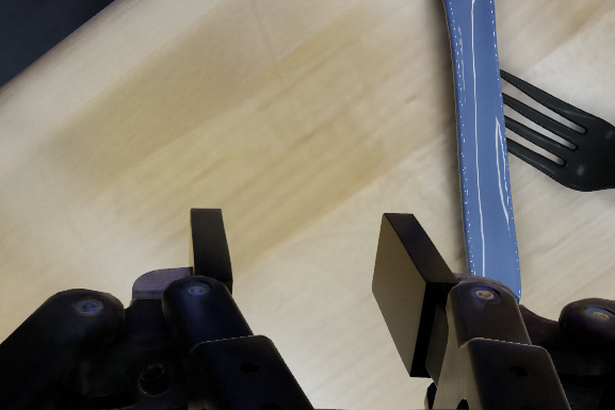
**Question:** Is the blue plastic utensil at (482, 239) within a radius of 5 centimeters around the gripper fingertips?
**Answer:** no

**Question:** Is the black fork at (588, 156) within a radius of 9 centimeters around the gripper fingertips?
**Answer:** no

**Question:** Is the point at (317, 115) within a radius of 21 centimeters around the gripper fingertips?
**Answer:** yes

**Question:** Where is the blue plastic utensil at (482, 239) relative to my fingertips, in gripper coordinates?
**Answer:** right 7.8 centimeters, down 3.2 centimeters, forward 7.1 centimeters

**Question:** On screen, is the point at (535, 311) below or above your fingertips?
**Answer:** below

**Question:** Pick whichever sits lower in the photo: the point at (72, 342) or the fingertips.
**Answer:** the point at (72, 342)

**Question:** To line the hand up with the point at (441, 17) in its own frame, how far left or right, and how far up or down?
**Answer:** right 6.0 centimeters, up 4.0 centimeters

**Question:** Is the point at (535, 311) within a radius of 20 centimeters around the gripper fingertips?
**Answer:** yes

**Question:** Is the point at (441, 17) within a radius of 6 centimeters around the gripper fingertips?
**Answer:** no

